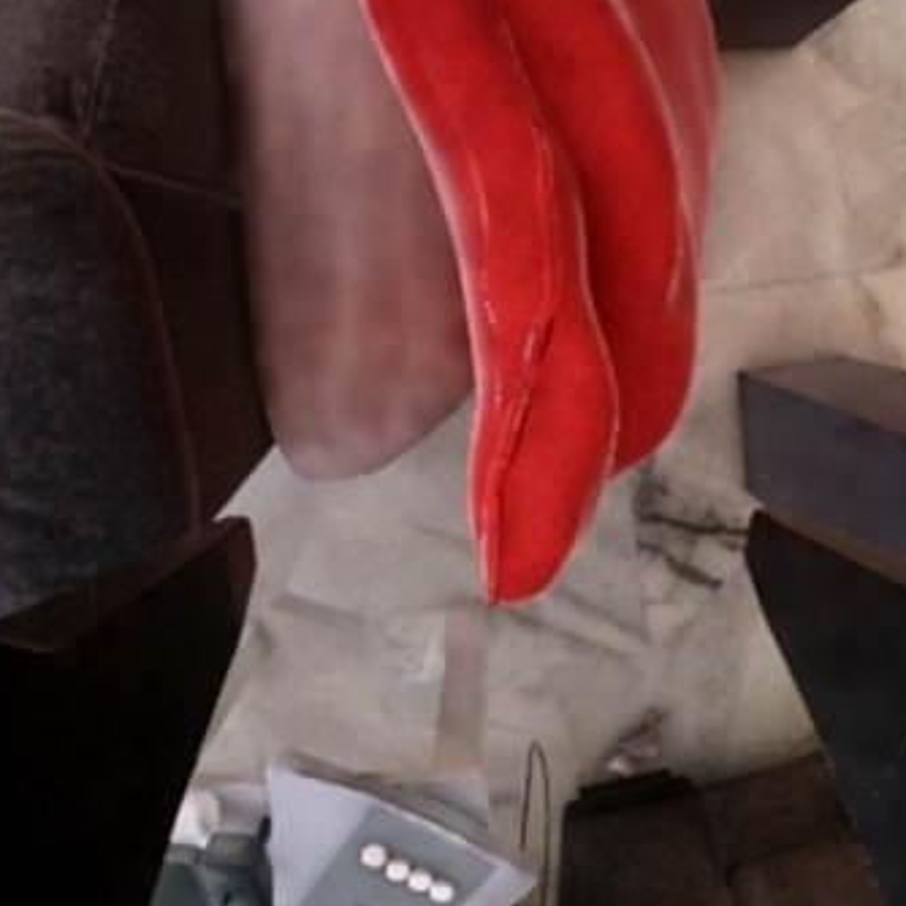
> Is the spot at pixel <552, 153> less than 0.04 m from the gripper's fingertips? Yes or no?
no
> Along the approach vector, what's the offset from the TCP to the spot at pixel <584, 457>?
0.050 m
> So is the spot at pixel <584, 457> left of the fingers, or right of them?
right
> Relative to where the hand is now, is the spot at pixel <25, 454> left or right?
left
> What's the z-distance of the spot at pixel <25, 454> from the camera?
0.176 m
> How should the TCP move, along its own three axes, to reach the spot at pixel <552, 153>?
0.017 m right, 0.070 m up, 0.079 m forward
